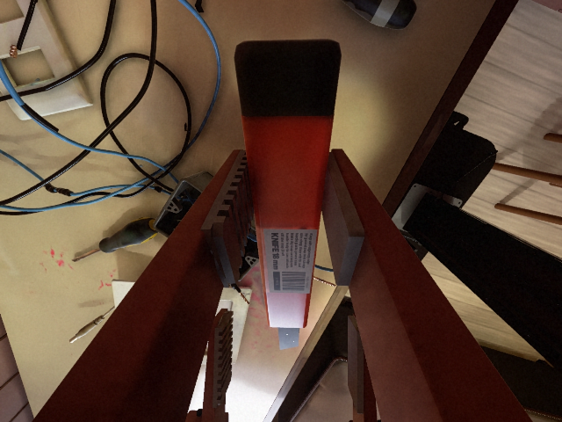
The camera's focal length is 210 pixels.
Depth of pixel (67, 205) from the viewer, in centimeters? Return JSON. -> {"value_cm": 19.2}
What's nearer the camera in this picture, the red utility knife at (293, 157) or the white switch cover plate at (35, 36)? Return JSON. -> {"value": "red utility knife"}
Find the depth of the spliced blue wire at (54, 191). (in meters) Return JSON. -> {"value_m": 0.200}
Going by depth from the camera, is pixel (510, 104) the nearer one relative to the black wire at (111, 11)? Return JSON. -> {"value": false}
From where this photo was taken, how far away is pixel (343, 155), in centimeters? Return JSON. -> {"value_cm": 6.6}
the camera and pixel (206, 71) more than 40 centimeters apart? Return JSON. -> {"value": false}
